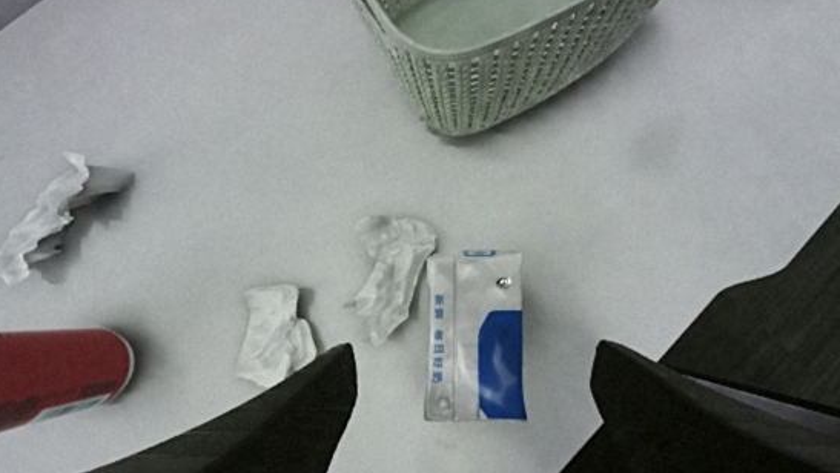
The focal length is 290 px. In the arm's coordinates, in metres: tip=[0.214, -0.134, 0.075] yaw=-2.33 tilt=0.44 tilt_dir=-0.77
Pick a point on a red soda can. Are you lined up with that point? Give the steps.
Red soda can: at (13, 370)
Spot straight below the gripper: (475, 358)
Gap right in the image ≈ -0.241 m
Gap up in the image ≈ -0.013 m
Image right, in the arm's axes = (cos(yaw), sin(yaw)) = (cos(-2.33), sin(-2.33)) = (-0.688, -0.725)
Image up, in the arm's axes = (-sin(yaw), cos(yaw)) = (0.725, -0.688)
Move = gap right · image right + gap up · image up = -0.241 · (-0.688, -0.725) + (-0.013) · (0.725, -0.688) = (0.156, 0.184) m
Target = tip + move = (0.214, -0.134) + (0.156, 0.184) = (0.370, 0.050) m
Length of the move = √(0.156² + 0.184²) = 0.241 m
Lined up (within 0.02 m)? 0.241 ≥ 0.02, so no
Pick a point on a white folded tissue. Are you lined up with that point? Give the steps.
White folded tissue: at (264, 352)
Spot straight below the gripper: (475, 358)
Gap right in the image ≈ -0.139 m
Gap up in the image ≈ -0.011 m, ignoring height (the point only appears above the landing spot because of the viewpoint)
Image right, in the arm's axes = (cos(yaw), sin(yaw)) = (cos(-2.33), sin(-2.33)) = (-0.688, -0.725)
Image up, in the arm's axes = (-sin(yaw), cos(yaw)) = (0.725, -0.688)
Move = gap right · image right + gap up · image up = -0.139 · (-0.688, -0.725) + (-0.011) · (0.725, -0.688) = (0.088, 0.108) m
Target = tip + move = (0.214, -0.134) + (0.088, 0.108) = (0.302, -0.026) m
Length of the move = √(0.088² + 0.108²) = 0.139 m
Lined up (within 0.02 m)? 0.139 ≥ 0.02, so no
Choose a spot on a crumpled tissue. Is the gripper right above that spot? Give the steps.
Crumpled tissue: at (8, 264)
Spot straight below the gripper: (475, 358)
Gap right in the image ≈ -0.317 m
Gap up in the image ≈ 0.049 m
Image right, in the arm's axes = (cos(yaw), sin(yaw)) = (cos(-2.33), sin(-2.33)) = (-0.688, -0.725)
Image up, in the arm's axes = (-sin(yaw), cos(yaw)) = (0.725, -0.688)
Move = gap right · image right + gap up · image up = -0.317 · (-0.688, -0.725) + 0.049 · (0.725, -0.688) = (0.254, 0.196) m
Target = tip + move = (0.214, -0.134) + (0.254, 0.196) = (0.468, 0.062) m
Length of the move = √(0.254² + 0.196²) = 0.321 m
Lined up (within 0.02 m)? 0.321 ≥ 0.02, so no
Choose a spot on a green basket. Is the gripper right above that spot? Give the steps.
Green basket: at (515, 6)
Spot straight below the gripper: (475, 358)
Gap right in the image ≈ 0.041 m
Gap up in the image ≈ 0.277 m
Image right, in the arm's axes = (cos(yaw), sin(yaw)) = (cos(-2.33), sin(-2.33)) = (-0.688, -0.725)
Image up, in the arm's axes = (-sin(yaw), cos(yaw)) = (0.725, -0.688)
Move = gap right · image right + gap up · image up = 0.041 · (-0.688, -0.725) + 0.277 · (0.725, -0.688) = (0.173, -0.220) m
Target = tip + move = (0.214, -0.134) + (0.173, -0.220) = (0.387, -0.354) m
Length of the move = √(0.173² + (-0.220)²) = 0.280 m
Lined up (within 0.02 m)? 0.280 ≥ 0.02, so no
